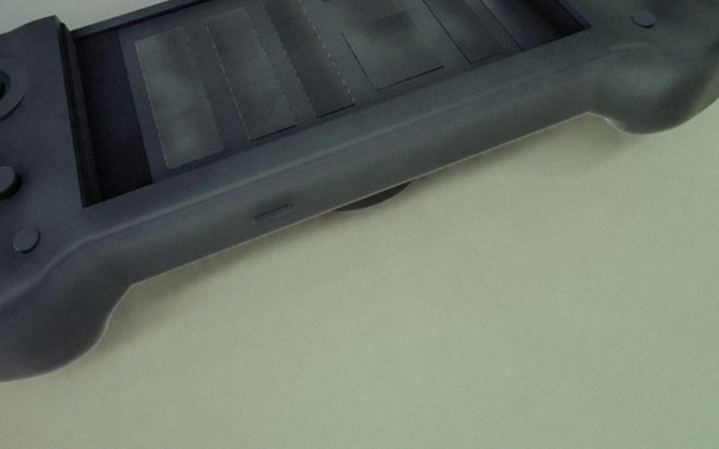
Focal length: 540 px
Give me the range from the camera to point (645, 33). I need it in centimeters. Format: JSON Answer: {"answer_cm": 12.5}
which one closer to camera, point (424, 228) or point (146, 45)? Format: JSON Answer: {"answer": "point (146, 45)"}
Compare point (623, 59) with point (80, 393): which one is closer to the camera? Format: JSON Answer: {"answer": "point (623, 59)"}
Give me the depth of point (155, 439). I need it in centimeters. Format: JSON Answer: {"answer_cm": 14.6}
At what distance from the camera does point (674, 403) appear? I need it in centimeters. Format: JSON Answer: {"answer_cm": 14.2}
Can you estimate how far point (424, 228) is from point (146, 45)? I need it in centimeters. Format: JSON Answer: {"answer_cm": 9.8}
